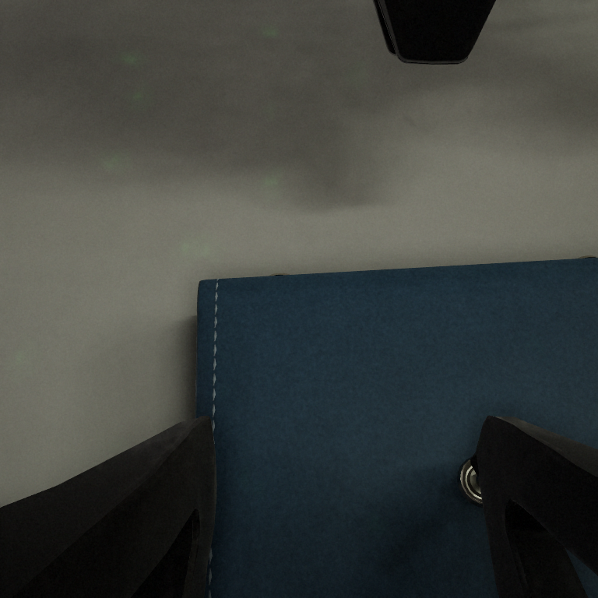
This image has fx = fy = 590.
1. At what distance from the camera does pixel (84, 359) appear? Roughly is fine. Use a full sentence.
Pixel (84, 359) sits 14 cm from the camera.
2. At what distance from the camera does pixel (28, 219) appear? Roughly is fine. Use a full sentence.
Pixel (28, 219) sits 16 cm from the camera.
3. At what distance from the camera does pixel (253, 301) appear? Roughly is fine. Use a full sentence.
Pixel (253, 301) sits 12 cm from the camera.
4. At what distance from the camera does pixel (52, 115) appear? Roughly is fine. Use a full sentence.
Pixel (52, 115) sits 18 cm from the camera.
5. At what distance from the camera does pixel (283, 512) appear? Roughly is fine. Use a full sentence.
Pixel (283, 512) sits 10 cm from the camera.
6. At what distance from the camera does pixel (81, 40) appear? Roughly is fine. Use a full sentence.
Pixel (81, 40) sits 19 cm from the camera.
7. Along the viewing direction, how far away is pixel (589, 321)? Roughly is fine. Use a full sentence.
Pixel (589, 321) lies at roughly 12 cm from the camera.
